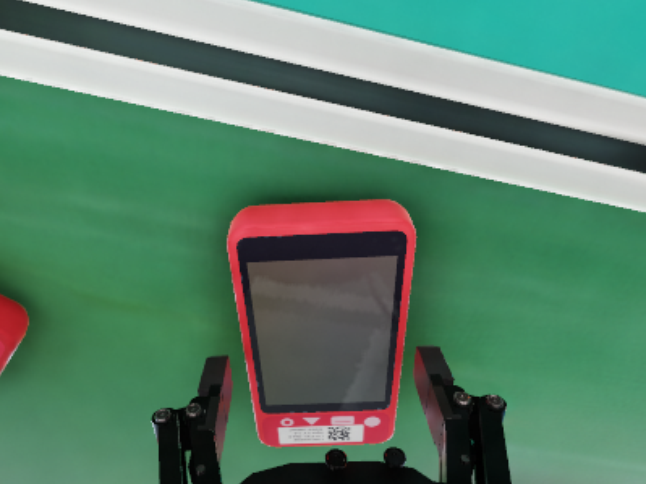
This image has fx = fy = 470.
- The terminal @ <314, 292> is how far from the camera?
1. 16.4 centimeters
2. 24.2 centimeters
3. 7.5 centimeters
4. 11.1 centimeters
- 1
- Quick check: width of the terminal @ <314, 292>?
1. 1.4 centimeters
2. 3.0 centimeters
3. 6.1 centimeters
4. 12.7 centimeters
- 3
